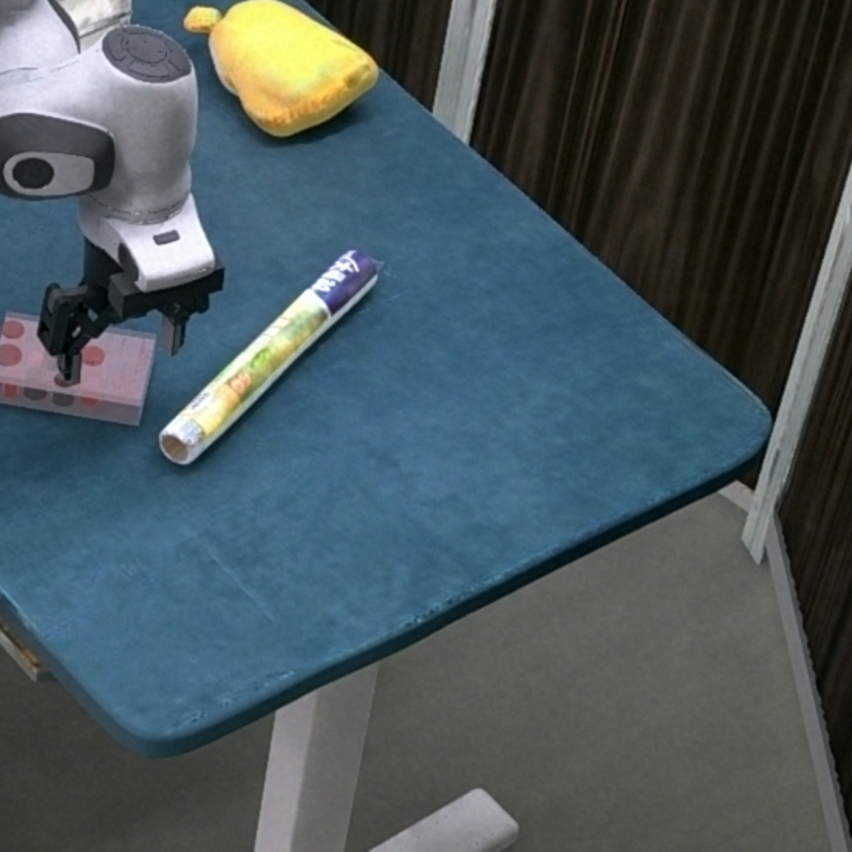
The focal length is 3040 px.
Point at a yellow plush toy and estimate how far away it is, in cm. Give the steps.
Pixel: (265, 57)
Opposite edges: (241, 3), (333, 115)
Span in the image = sqrt((333 - 241)**2 + (115 - 3)**2) = 145 px
Real span ~ 14.7 cm
Depth = focal length * real span / span in the image = 3040 * 14.7 / 145 = 308.2 cm
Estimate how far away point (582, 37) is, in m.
3.479
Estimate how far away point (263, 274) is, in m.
2.761
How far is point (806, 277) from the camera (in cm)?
338.0
